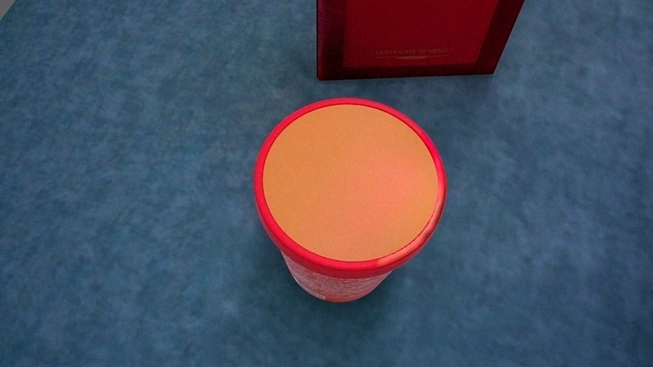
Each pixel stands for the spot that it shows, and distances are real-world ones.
Prompt: distance from point (322, 167) to point (317, 30)?
Response: They're about 17.2 centimetres apart.

Prompt: distance from point (271, 183) to point (363, 41)?
Response: They're about 19.5 centimetres apart.

Prompt: distance from point (361, 204) to point (321, 72)?
Response: They're about 21.4 centimetres apart.

Prompt: Pick the nearer of point (317, 30) and point (271, 183).
Response: Should be point (271, 183).

Prompt: How far does point (322, 167) lie from the point of view of this shot?
Response: It's about 34.2 centimetres away.

Prompt: how far past point (361, 204) is point (495, 37), depth-wise
Response: Looks like 15.5 centimetres.

Prompt: Tell me how far into the scene point (363, 41) sits, measured from the camera.
Response: 48.1 centimetres from the camera.

